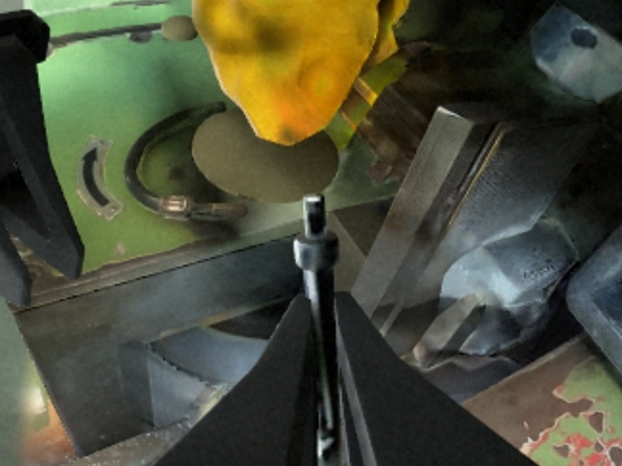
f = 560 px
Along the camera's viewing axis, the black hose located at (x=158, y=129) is 36.9 cm out.
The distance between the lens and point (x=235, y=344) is 37.8 cm.
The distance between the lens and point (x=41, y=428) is 48.1 cm.
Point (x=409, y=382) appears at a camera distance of 7.2 cm.
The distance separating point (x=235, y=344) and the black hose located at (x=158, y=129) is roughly 15.8 cm.
